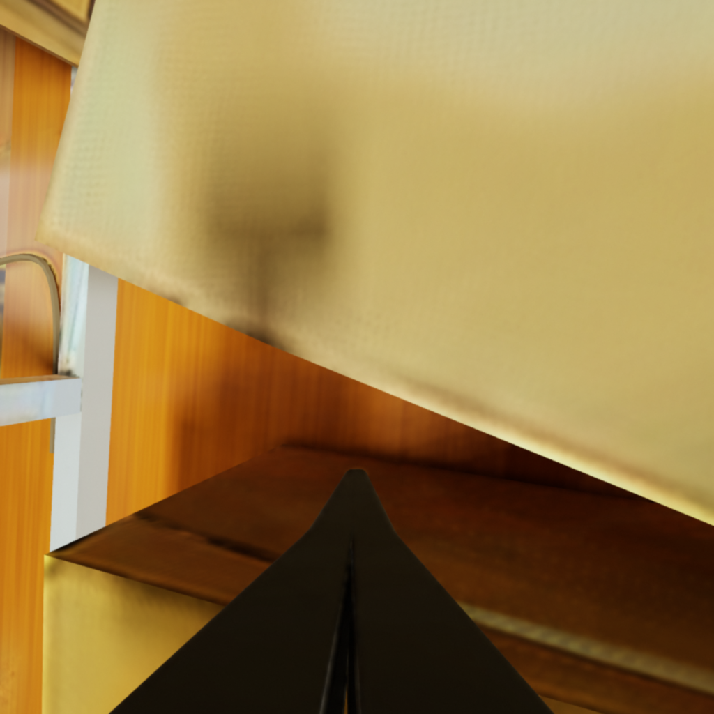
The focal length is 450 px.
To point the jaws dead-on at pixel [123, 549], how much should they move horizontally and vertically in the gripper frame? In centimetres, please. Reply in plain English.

That's 7.9 centimeters to the left and 4.6 centimeters down.

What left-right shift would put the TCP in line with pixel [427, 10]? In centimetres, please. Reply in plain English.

For pixel [427, 10]: 1.7 centimeters to the right.

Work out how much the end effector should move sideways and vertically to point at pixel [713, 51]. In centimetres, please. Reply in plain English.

That's 7.7 centimeters to the right and 9.6 centimeters up.

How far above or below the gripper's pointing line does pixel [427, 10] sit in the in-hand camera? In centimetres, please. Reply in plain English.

10.9 centimeters up in the tool frame.

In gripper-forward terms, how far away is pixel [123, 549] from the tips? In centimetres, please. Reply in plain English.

1.9 centimeters forward.

